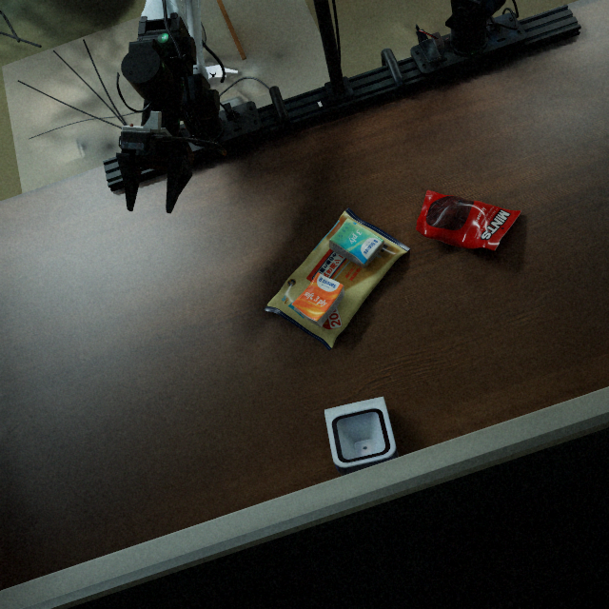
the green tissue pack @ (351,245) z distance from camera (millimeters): 1252
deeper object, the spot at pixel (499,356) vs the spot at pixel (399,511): spot at pixel (499,356)
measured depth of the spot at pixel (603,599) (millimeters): 1018
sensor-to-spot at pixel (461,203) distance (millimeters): 1271
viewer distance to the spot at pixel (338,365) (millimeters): 1224
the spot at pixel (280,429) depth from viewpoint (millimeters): 1193
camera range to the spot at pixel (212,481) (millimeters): 1174
